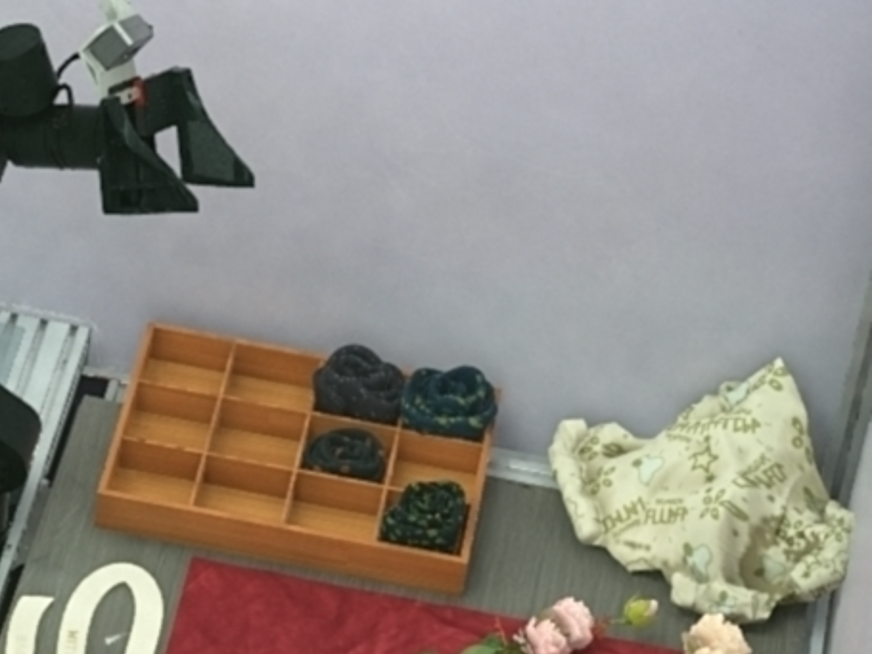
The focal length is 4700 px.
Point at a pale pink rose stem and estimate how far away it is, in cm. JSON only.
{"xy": [570, 633], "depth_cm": 426.2}
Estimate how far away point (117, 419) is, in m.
4.495
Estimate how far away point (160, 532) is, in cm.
435.5
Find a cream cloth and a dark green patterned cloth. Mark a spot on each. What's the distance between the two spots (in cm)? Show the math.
Cream cloth: at (673, 507), depth ≈ 436.8 cm
Dark green patterned cloth: at (434, 522), depth ≈ 431.6 cm
Gap across the image ≈ 22.6 cm
Depth gap = 436.8 − 431.6 = 5.2 cm
Straight-line distance = √(gap across the image² + depth gap²) = √(22.6² + 5.2²) = 23.2 cm
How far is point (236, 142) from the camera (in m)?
4.422
